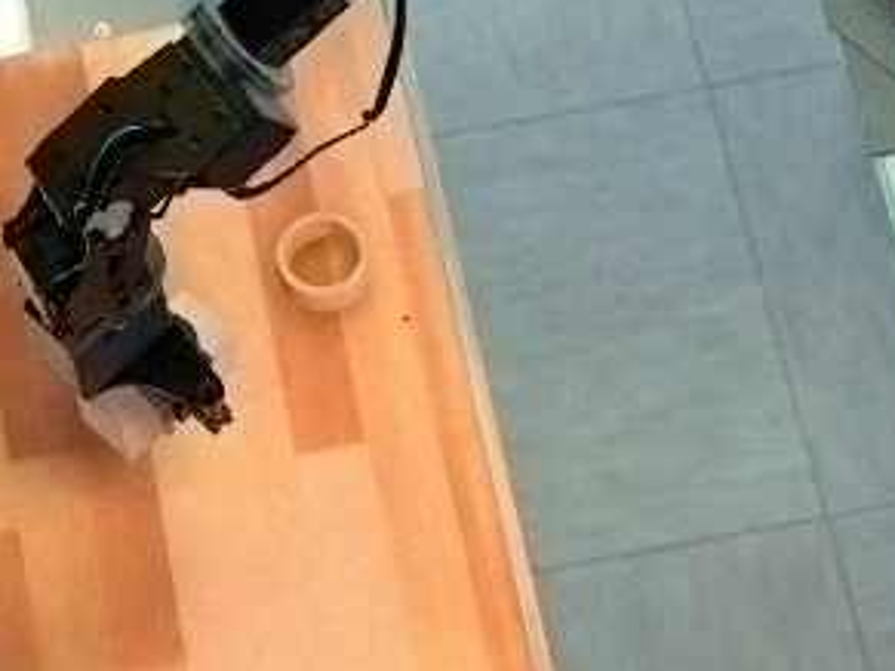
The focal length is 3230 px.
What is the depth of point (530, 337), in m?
1.983
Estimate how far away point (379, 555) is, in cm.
133.8
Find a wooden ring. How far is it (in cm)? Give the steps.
Location: (321, 297)
Opposite edges: (324, 212), (324, 310)
Span in the image = 310 − 212 = 98 px
Real span ≈ 4.4 cm
Depth = focal length × real span / span in the image = 3230 × 4.4 / 98 = 145.0 cm
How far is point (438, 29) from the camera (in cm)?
208.8
